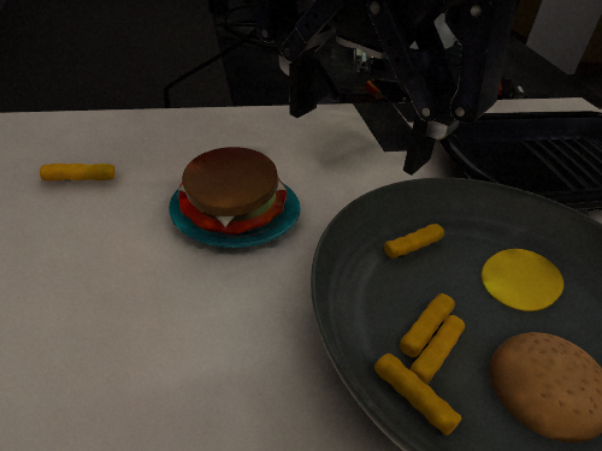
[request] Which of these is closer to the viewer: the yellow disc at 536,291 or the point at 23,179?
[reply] The yellow disc at 536,291.
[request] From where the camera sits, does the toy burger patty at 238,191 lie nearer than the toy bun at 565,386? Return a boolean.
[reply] False
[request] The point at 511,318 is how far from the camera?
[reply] About 30.7 cm.
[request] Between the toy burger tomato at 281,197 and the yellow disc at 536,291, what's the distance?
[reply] About 19.9 cm.
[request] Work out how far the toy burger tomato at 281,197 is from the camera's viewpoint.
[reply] About 36.5 cm.
